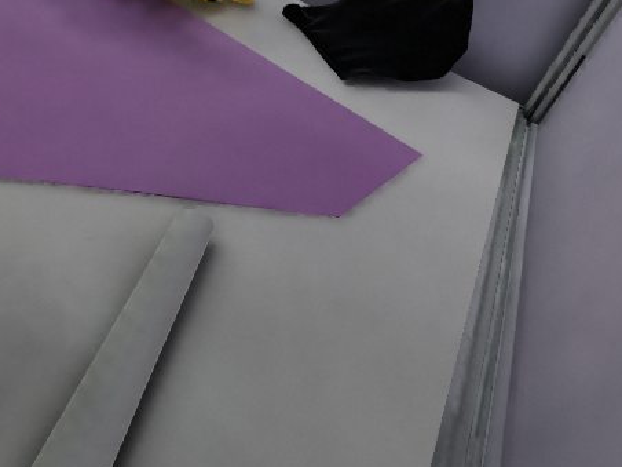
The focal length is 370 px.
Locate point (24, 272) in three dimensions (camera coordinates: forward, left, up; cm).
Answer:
(19.8, 13.9, -1.9)

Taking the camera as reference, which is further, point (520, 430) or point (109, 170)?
point (109, 170)

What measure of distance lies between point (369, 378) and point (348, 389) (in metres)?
0.013

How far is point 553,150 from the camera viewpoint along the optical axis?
0.423 m

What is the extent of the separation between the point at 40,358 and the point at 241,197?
0.459 ft

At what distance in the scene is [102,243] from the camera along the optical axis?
0.219 m

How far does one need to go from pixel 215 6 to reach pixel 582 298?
0.565m

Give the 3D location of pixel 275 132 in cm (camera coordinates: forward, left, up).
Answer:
(33.4, 2.9, 9.0)

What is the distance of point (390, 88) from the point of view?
0.475 metres

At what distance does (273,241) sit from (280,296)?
0.043 metres

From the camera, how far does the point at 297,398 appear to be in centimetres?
17.7

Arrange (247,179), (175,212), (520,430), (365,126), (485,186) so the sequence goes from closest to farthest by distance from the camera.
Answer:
(520,430) < (175,212) < (247,179) < (485,186) < (365,126)

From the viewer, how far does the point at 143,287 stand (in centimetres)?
18.1

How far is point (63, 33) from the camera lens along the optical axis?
372 millimetres

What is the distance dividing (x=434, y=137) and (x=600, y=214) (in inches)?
8.18

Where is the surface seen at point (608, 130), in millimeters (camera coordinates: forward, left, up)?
(292, -259, 90)

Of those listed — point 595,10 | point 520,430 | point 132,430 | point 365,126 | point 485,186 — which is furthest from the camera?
point 595,10

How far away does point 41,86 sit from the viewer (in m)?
0.307

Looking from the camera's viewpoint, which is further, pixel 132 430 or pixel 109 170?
pixel 109 170

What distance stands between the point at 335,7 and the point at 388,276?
52.0 cm

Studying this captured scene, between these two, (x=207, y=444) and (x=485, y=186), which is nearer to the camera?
(x=207, y=444)

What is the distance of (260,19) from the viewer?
53.8 centimetres

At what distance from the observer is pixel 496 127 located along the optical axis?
47.0 cm
